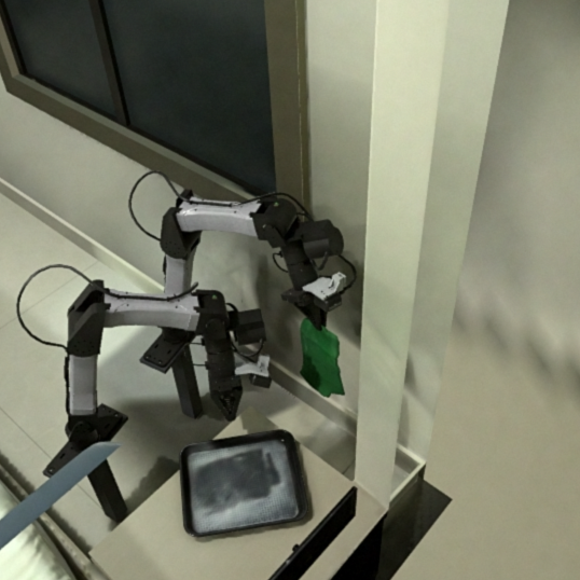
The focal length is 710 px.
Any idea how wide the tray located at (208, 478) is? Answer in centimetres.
25 cm
